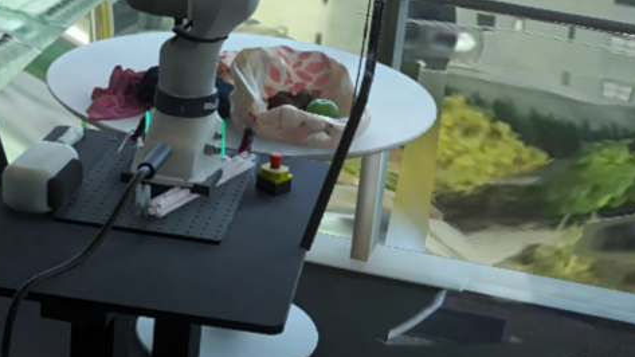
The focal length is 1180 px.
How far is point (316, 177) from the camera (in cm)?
245.8
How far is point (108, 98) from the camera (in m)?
2.78
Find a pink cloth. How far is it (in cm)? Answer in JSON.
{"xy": [112, 105], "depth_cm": 276.0}
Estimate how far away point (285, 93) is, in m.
2.82
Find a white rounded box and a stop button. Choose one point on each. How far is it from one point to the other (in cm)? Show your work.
White rounded box: at (43, 169), depth ≈ 210.6 cm
Stop button: at (275, 173), depth ≈ 232.0 cm
Difference across the image ≈ 39.9 cm
Depth difference = 232.0 − 210.6 = 21.4 cm
Straight-line distance = √(difference across the image² + depth difference²) = √(39.9² + 21.4²) = 45.3 cm
